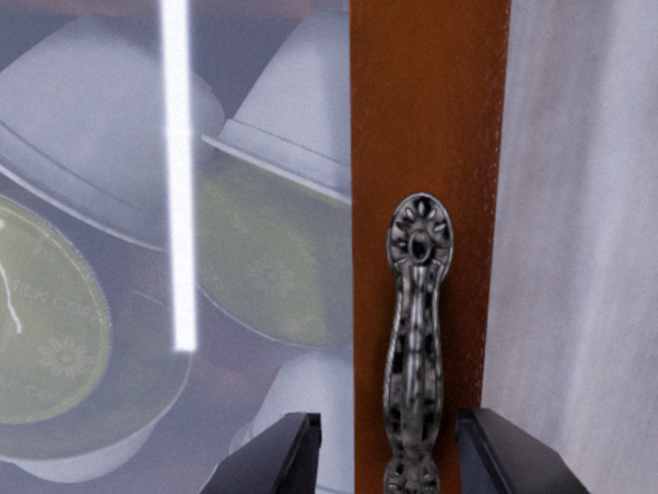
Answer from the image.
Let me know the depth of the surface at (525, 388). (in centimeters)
Approximately 14.9 cm.
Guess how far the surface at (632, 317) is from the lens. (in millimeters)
The camera is 136 mm from the surface at (632, 317).
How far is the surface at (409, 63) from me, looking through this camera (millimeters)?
Approximately 72 mm.
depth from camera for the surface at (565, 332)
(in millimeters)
Looks like 141 mm.
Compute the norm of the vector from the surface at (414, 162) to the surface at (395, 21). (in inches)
My estimate is 0.8 in.
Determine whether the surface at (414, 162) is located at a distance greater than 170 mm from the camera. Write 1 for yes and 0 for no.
0
